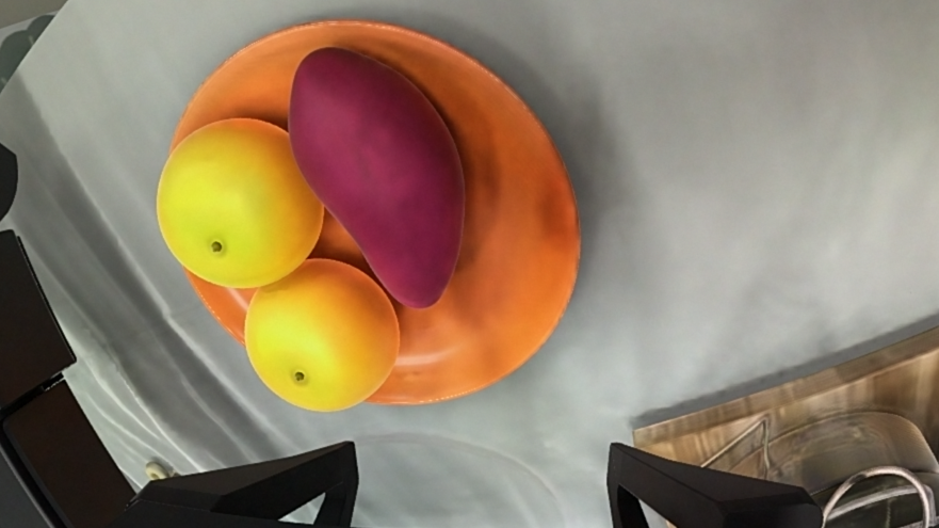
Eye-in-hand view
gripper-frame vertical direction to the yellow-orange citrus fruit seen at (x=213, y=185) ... Up.
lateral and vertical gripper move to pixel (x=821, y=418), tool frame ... Move 18 centimeters right and 5 centimeters down.
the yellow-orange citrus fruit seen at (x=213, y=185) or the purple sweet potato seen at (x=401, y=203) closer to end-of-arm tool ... The purple sweet potato.
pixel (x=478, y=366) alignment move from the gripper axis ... 1 centimeter to the left, then 2 centimeters down.
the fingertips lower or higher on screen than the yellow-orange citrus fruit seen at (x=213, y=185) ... Lower.
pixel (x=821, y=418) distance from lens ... 27 centimeters.
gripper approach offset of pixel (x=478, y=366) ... 13 centimeters.
